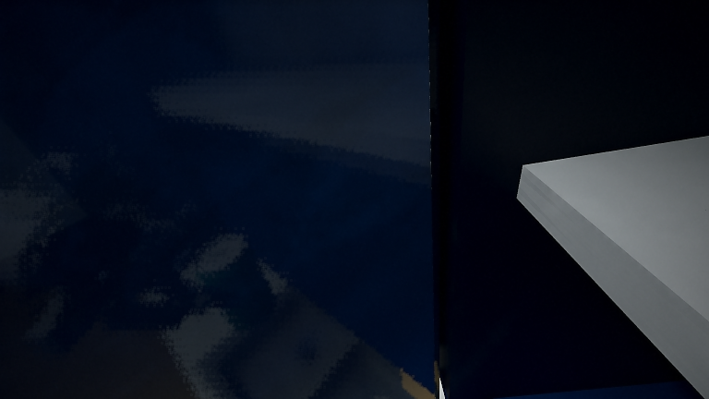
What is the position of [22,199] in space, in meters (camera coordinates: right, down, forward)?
(-0.082, 0.000, 0.068)

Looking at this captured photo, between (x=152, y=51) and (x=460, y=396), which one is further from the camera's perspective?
(x=460, y=396)

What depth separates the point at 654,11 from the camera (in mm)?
91

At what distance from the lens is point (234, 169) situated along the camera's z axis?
86mm

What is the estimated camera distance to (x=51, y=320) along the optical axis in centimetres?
8.3

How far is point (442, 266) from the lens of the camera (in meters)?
0.193

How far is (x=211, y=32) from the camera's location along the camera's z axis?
2.70 inches

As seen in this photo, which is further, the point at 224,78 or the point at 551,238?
the point at 551,238

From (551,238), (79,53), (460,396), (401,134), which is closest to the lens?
(79,53)

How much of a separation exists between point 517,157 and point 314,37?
9.7cm

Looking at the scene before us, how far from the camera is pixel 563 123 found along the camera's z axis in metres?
0.112

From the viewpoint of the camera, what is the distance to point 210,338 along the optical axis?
0.112 metres

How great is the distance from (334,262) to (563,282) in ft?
0.481

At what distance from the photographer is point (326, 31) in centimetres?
7.9

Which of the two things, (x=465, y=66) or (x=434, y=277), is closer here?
(x=465, y=66)

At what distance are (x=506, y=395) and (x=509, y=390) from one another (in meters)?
0.012

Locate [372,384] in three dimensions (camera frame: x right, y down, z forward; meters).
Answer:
(0.012, 0.128, 0.189)

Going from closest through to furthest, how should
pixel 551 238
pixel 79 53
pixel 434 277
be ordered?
pixel 79 53 → pixel 551 238 → pixel 434 277

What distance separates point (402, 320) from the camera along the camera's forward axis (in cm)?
16.7

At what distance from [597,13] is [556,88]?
0.024 meters

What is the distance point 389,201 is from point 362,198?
0.014 meters

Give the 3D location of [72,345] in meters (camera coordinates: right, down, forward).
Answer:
(-0.092, 0.048, 0.089)

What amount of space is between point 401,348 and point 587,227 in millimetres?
138
